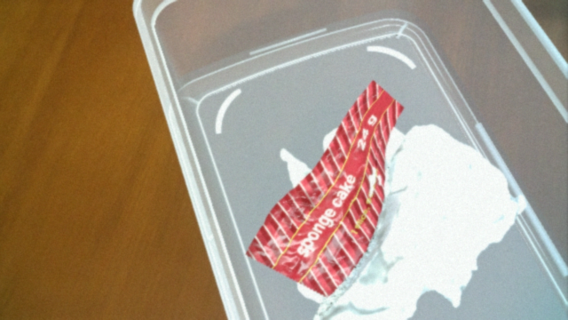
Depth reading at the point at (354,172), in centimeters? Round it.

34 centimetres.

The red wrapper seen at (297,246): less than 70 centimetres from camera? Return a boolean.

True

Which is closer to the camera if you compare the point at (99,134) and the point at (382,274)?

The point at (382,274).

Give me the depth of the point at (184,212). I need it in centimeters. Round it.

37 centimetres.

